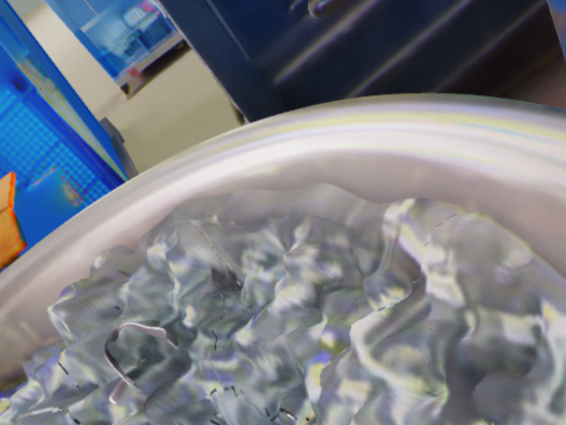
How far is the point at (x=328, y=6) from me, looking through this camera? About 0.919 metres
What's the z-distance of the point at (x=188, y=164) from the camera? About 0.256 metres
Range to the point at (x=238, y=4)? About 0.875 metres
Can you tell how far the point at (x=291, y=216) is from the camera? About 0.225 metres
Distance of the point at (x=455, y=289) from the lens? About 0.166 metres
